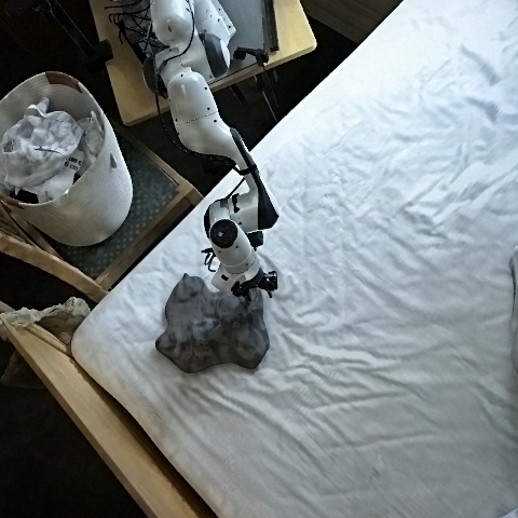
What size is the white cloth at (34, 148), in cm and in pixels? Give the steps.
Physical size ≈ 27.9 cm
Edge pixels: (1, 187), (66, 113)
Size in pixels = √((66 - 1)² + (187 - 113)²) = 98 px
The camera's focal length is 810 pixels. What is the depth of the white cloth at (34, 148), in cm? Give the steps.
Distance = focal length · physical size / size in pixels = 810 · 27.9 / 98 = 230.6 cm
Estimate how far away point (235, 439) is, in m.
2.11
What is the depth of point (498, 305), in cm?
202.3
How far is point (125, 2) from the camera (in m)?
2.56
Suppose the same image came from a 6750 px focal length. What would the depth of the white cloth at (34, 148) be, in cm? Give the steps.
Distance = focal length · physical size / size in pixels = 6750 · 27.9 / 98 = 1921.7 cm
